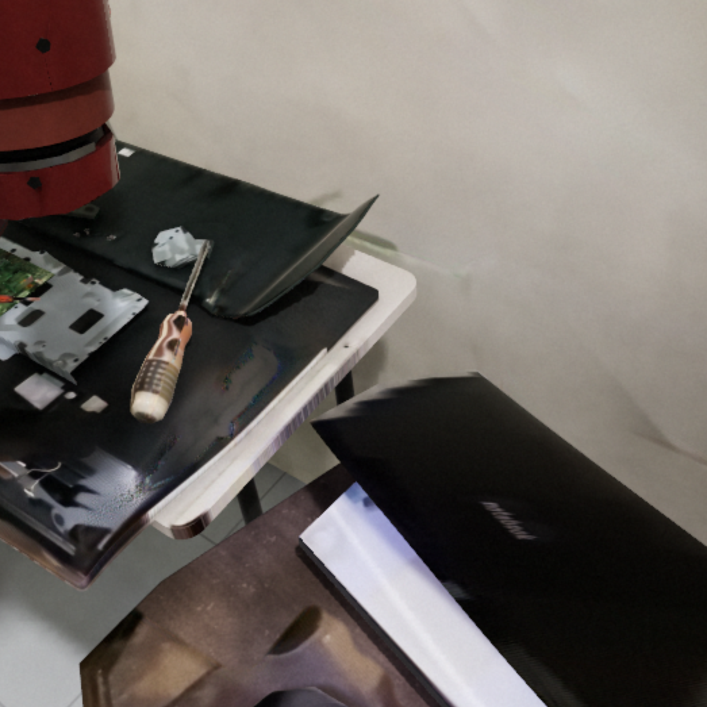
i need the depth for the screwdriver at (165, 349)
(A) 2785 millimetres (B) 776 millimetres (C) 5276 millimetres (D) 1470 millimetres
(B) 776 millimetres
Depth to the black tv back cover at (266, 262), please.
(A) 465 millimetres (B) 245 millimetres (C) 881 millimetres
(C) 881 millimetres
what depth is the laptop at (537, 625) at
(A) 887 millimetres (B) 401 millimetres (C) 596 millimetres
(C) 596 millimetres
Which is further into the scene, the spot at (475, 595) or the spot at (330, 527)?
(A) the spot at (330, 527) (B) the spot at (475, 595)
(A) the spot at (330, 527)
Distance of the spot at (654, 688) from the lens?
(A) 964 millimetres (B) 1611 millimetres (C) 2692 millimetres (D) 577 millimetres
(D) 577 millimetres
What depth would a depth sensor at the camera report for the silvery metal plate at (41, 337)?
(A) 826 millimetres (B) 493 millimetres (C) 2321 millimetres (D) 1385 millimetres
(A) 826 millimetres
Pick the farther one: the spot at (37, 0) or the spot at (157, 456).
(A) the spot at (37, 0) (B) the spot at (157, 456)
(B) the spot at (157, 456)
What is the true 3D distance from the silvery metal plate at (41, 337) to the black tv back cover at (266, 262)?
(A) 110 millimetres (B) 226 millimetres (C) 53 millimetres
(B) 226 millimetres
